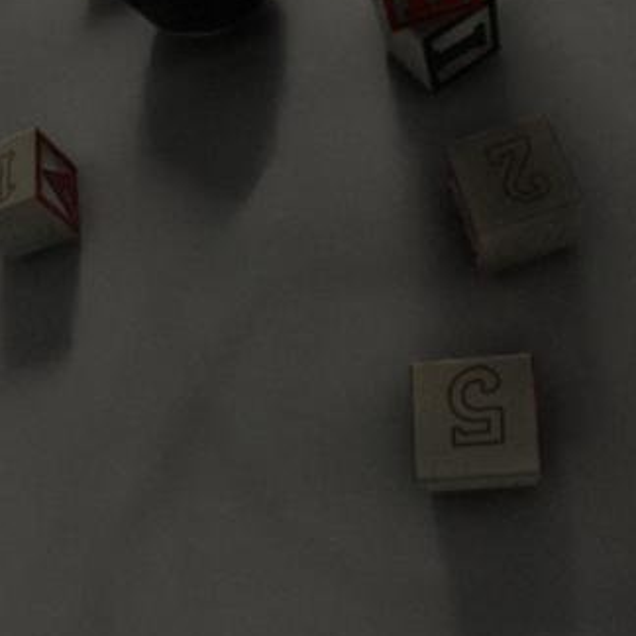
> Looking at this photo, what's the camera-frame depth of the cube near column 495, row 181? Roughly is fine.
Approx. 8 inches
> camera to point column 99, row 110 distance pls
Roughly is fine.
Approx. 11 inches
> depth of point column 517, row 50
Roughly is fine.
Approx. 9 inches
